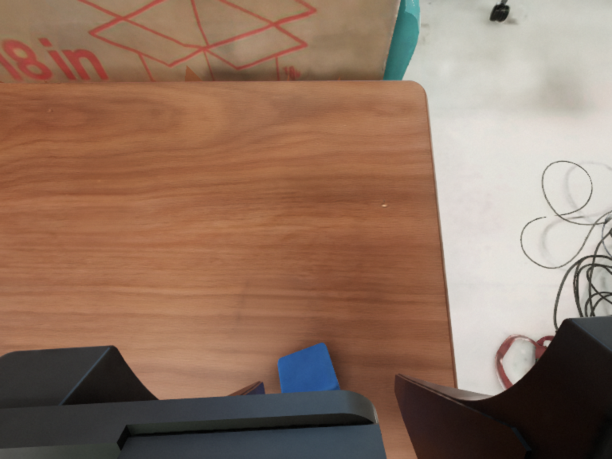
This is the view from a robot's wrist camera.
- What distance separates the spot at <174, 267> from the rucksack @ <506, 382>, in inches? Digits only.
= 38.2
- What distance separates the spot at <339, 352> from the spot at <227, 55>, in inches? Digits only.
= 8.6
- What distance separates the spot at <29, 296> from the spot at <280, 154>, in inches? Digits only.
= 7.1
